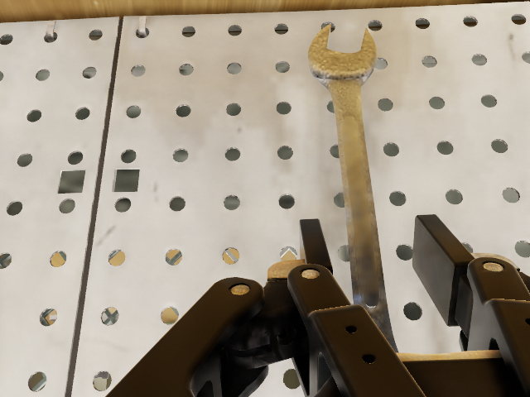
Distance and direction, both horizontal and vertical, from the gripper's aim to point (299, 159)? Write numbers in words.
left: two centimetres and up: one centimetre
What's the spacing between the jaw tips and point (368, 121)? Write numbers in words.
eight centimetres
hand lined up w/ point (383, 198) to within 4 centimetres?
yes
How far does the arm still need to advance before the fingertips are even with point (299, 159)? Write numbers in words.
six centimetres
